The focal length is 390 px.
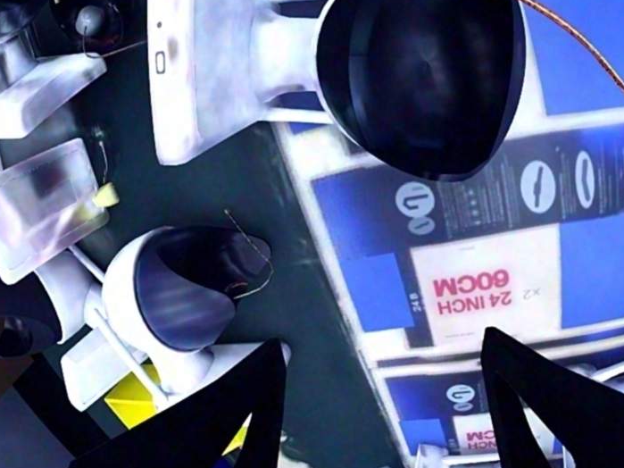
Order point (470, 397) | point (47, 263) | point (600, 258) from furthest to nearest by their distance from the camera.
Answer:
point (47, 263) → point (470, 397) → point (600, 258)

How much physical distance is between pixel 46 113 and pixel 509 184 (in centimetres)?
37.0

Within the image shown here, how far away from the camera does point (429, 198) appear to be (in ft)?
0.959

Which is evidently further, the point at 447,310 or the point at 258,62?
the point at 447,310

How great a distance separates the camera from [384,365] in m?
0.381

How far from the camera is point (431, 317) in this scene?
1.112 ft

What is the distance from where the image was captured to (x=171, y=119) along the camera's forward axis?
17.1 cm

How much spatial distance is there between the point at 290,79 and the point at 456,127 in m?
0.119

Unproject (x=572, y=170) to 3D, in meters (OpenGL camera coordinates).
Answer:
(0.196, 0.052, -0.245)

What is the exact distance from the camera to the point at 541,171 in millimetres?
254

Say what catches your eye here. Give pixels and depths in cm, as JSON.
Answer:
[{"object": "housing", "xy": [419, 91], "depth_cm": 17.1}]

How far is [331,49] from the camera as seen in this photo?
0.545 feet

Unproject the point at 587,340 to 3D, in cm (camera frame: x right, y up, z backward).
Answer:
(26.7, -10.2, -29.9)

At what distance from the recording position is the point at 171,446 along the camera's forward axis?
0.184 feet

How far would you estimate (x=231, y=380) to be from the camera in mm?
84

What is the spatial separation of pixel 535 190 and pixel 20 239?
46.6 cm

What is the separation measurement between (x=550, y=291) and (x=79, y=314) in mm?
516

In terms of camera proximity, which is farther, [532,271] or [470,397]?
[470,397]
